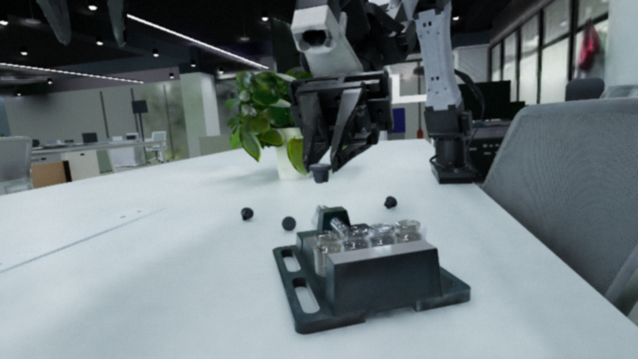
(1) Camera distance of the clear glass vial at (x=379, y=236)?
A. 164 millimetres
B. 262 millimetres
C. 103 millimetres
D. 418 millimetres
Solution: B
(2) Looking at this photo, would you say the black bench vise at (x=357, y=297) is nearer to the camera than the point at (x=192, y=292)?
A. Yes
B. No
Solution: A
(3) quick q: the point at (x=415, y=184) farther from cam than the point at (x=109, y=320)?
A. No
B. Yes
Solution: B
(4) Tell me the distance from the camera to the point at (x=233, y=353).
A. 216 millimetres
B. 335 millimetres
C. 806 millimetres
D. 520 millimetres
Solution: A
(5) How far back from the lens is the point at (x=458, y=159)?
A. 262 millimetres
B. 747 millimetres
C. 1261 millimetres
D. 442 millimetres
Solution: B
